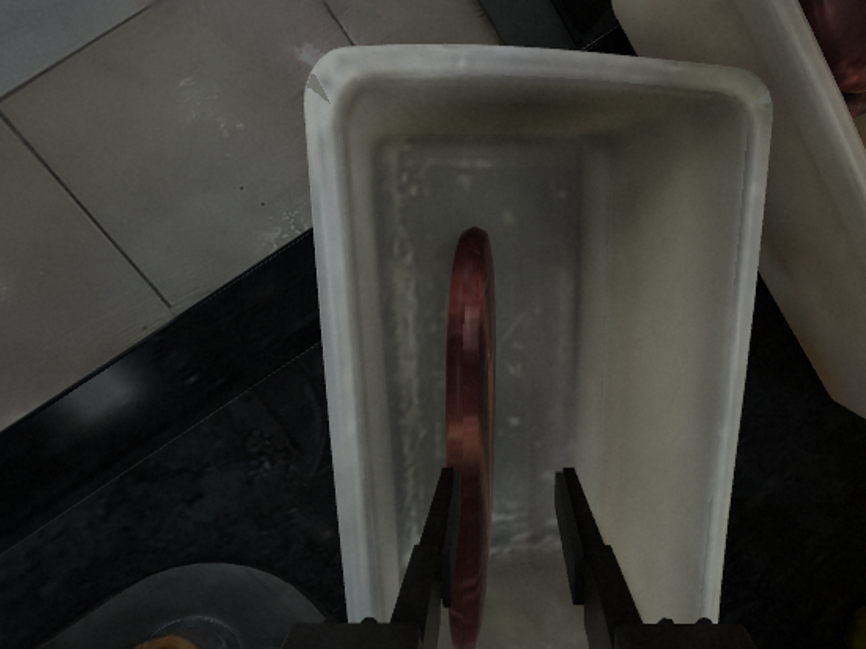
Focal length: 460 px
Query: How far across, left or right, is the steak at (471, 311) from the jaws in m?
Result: Left by 0.015 m
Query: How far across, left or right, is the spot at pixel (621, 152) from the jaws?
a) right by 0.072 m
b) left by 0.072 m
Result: a
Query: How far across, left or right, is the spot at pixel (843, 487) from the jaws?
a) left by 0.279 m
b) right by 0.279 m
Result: b
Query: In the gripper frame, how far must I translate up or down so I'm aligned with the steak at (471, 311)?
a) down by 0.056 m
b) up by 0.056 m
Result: b
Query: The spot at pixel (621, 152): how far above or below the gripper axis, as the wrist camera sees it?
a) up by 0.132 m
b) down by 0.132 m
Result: a
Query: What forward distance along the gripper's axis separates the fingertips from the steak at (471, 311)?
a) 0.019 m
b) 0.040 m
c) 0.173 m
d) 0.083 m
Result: b
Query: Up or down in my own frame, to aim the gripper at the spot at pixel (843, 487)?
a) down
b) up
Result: a
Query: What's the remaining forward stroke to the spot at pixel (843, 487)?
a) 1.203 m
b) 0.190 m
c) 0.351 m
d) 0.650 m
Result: b
